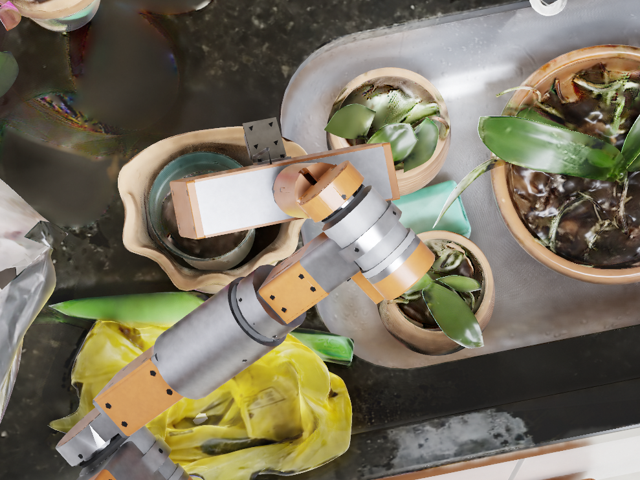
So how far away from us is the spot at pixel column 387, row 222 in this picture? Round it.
1.5 metres.
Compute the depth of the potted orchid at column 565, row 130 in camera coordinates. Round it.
2.0 metres.
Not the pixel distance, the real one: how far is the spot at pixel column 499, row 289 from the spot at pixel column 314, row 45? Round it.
0.3 metres.
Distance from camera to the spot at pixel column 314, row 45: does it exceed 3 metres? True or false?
False.
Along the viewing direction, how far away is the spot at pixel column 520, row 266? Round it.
2.1 metres.
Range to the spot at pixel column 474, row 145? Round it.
2.1 metres.
